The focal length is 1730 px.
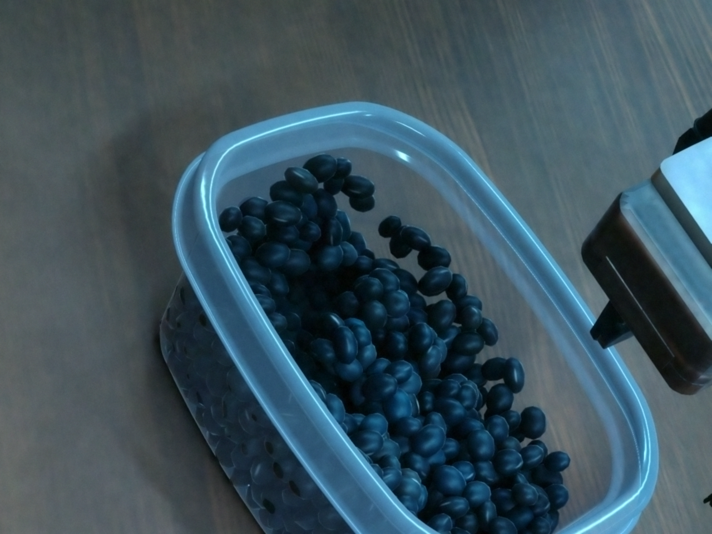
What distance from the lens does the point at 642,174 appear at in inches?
28.48

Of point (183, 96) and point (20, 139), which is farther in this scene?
point (183, 96)

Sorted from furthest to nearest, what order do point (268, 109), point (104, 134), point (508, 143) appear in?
point (508, 143)
point (268, 109)
point (104, 134)

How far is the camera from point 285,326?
1.732 feet

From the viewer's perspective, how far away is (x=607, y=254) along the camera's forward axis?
36.2 cm

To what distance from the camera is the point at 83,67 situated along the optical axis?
0.614m

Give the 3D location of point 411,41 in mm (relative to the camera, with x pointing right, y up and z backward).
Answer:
(23, 92, -706)

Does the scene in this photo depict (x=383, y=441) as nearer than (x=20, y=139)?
Yes

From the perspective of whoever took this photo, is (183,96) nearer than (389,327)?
No

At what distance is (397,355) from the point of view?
0.545 meters

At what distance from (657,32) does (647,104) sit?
0.052 meters

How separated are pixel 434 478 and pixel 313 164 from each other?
0.347ft

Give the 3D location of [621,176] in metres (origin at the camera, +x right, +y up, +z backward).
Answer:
(0.110, 0.037, -0.716)

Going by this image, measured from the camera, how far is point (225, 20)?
2.174 feet

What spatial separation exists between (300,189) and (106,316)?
7.5 centimetres

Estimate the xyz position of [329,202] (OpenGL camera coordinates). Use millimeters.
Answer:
(-9, 21, -558)

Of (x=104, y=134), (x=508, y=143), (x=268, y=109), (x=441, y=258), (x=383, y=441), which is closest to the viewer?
(x=383, y=441)

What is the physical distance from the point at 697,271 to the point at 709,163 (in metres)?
0.023

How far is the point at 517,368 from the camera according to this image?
54.9 cm

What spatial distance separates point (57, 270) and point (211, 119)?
0.329 feet

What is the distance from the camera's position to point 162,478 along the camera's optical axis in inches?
20.76

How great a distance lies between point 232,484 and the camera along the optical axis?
53.2 cm

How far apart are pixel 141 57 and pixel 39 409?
0.532 feet
